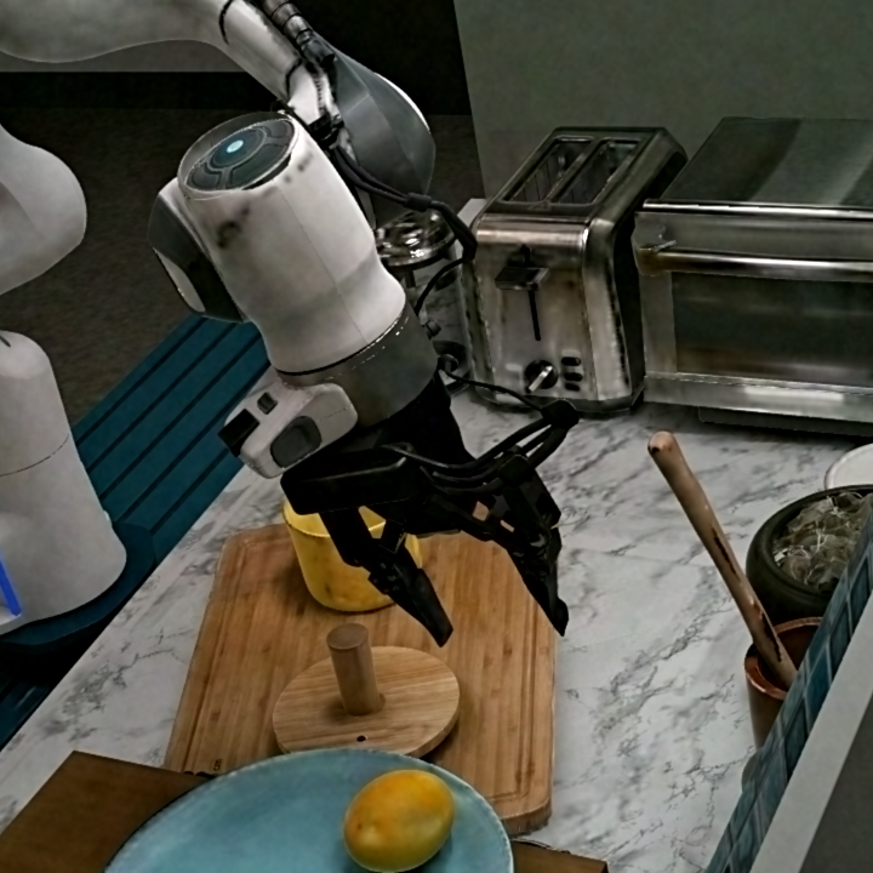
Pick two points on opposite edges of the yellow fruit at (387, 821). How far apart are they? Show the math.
True span: about 6.6 cm
Endpoints: (344, 821), (453, 821)
Span in pixels = 453 - 344 = 109 px
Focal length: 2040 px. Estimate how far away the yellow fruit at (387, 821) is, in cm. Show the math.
Distance = focal length * true span / span in pixels = 2040 * 6.6 / 109 = 123.5 cm
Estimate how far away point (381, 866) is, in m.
1.218
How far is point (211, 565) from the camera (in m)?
1.831
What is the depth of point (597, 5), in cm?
216.8
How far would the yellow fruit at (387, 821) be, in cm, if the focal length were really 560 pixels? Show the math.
Distance = focal length * true span / span in pixels = 560 * 6.6 / 109 = 33.9 cm
